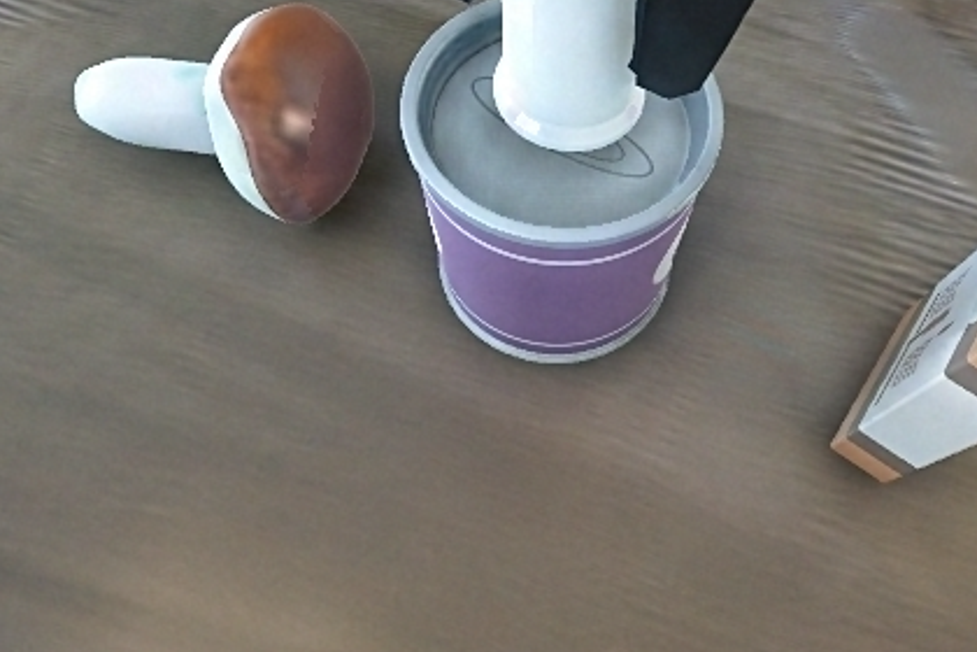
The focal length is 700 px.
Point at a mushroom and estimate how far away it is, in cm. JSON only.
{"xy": [303, 129], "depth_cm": 16.5}
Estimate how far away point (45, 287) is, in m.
0.181
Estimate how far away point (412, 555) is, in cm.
15.8
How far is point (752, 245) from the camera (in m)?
0.198
